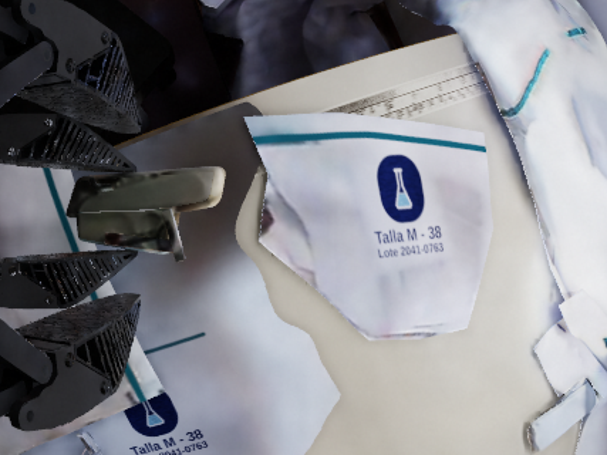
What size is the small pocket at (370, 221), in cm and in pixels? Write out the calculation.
Real span: about 17.5 cm
Edge pixels: (365, 115), (377, 339)
Span in the image = sqrt((377 - 365)^2 + (339 - 115)^2) = 224 px
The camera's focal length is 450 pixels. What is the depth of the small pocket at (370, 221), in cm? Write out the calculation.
Depth = focal length * real span / span in the image = 450 * 17.5 / 224 = 35.2 cm
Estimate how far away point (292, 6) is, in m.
0.645
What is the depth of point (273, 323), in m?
0.320
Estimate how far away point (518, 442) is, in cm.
36.4
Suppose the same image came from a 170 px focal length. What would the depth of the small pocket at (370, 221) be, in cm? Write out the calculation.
Depth = focal length * real span / span in the image = 170 * 17.5 / 224 = 13.3 cm
